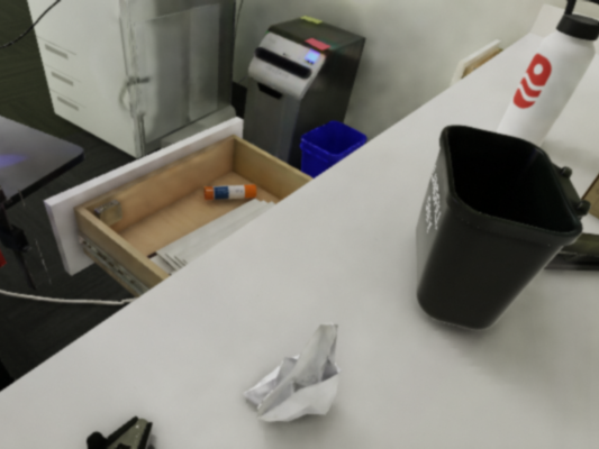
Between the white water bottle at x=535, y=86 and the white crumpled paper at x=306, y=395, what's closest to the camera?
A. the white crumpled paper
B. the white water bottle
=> A.
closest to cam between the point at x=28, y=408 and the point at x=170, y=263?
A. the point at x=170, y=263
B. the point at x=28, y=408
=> B.
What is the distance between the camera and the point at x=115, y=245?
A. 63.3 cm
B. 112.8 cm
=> A.
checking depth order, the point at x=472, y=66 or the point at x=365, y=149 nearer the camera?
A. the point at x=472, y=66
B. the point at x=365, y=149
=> B.
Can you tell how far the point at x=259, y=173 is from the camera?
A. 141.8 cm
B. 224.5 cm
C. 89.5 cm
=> C.
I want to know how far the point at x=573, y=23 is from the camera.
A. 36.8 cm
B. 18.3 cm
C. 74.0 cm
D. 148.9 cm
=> C.
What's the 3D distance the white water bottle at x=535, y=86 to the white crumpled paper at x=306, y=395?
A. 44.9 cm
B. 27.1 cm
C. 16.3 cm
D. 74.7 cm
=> D.
